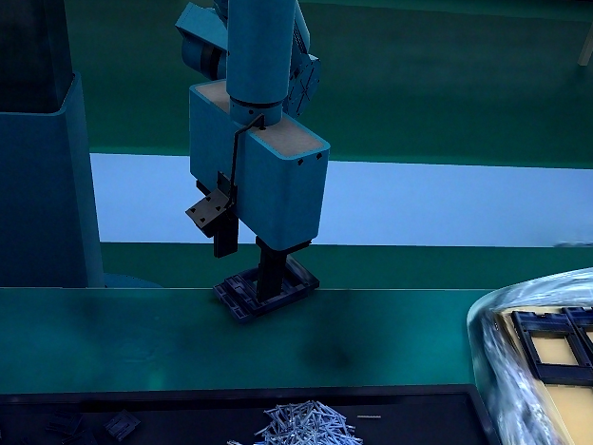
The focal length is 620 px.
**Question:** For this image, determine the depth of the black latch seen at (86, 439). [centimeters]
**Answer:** That's 45.6 cm.

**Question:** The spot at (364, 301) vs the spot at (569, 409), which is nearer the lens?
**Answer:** The spot at (569, 409) is closest.

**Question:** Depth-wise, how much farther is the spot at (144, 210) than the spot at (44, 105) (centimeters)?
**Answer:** Approximately 127.5 cm.

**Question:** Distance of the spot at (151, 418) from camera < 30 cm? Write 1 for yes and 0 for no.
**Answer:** 0

